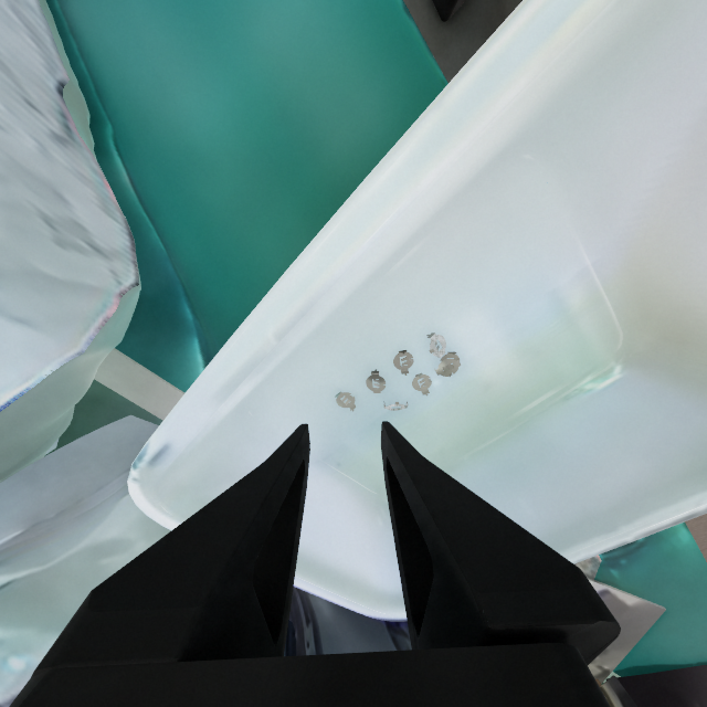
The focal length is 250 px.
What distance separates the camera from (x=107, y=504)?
0.591 ft

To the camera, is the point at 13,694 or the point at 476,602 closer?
the point at 476,602

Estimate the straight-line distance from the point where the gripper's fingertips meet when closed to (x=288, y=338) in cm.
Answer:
5.4

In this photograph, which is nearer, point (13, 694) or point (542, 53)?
point (542, 53)

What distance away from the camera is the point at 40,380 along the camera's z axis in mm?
123

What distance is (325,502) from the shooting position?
0.831 feet

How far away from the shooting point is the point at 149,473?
0.145 m

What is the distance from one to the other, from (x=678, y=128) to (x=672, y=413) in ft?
0.620

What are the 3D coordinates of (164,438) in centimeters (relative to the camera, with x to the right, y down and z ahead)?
(-10.1, 4.5, 13.3)

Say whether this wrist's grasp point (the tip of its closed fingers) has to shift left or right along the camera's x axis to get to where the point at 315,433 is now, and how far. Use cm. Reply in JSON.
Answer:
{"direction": "left", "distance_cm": 3.5}

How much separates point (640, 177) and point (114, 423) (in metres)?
0.398

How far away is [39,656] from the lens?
138 millimetres

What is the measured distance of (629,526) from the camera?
176mm

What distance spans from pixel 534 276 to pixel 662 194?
69mm

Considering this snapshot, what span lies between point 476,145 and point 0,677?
1.110 feet

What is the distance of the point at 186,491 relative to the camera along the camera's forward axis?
0.573ft

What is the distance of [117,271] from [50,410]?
96 mm

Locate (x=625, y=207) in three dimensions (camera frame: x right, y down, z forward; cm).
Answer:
(16.2, -8.7, 14.8)

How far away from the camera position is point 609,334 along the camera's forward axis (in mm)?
213

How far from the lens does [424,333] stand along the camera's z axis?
20.9 cm

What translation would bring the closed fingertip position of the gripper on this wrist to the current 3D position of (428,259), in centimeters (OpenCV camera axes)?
(5.8, -10.5, 7.0)

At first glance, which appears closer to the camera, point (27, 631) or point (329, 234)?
point (329, 234)

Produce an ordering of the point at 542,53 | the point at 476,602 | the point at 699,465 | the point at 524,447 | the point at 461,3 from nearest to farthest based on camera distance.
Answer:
1. the point at 476,602
2. the point at 542,53
3. the point at 699,465
4. the point at 524,447
5. the point at 461,3

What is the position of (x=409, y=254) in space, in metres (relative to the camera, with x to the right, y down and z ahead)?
(0.040, -0.072, 0.181)

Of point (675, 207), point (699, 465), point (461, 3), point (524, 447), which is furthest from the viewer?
point (461, 3)

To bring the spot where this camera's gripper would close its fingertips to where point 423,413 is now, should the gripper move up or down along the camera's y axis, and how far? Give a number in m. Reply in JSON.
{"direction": "down", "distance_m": 0.024}

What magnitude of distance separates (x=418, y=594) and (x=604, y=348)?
0.852ft
